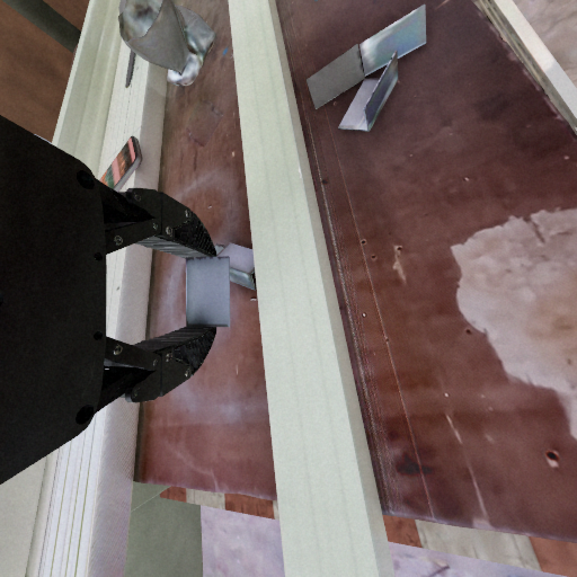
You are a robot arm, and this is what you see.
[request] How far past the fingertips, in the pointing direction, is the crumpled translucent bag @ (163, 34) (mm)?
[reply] Around 127 mm to go.
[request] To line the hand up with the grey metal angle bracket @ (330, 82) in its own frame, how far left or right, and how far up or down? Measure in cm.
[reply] Go 11.7 cm to the right and 23.5 cm up.
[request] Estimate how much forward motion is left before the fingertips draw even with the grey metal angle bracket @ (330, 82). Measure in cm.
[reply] About 5.9 cm along the axis.
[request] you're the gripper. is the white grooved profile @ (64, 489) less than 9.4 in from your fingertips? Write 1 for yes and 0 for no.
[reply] 0
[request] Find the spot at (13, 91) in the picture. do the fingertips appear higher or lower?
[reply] In the picture, the fingertips appear lower than the spot at (13, 91).
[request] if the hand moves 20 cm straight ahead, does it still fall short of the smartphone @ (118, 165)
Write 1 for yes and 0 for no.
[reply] 0
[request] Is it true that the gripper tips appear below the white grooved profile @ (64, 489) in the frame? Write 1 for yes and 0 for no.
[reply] 0.
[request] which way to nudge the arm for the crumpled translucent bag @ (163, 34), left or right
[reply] Left, no doubt.
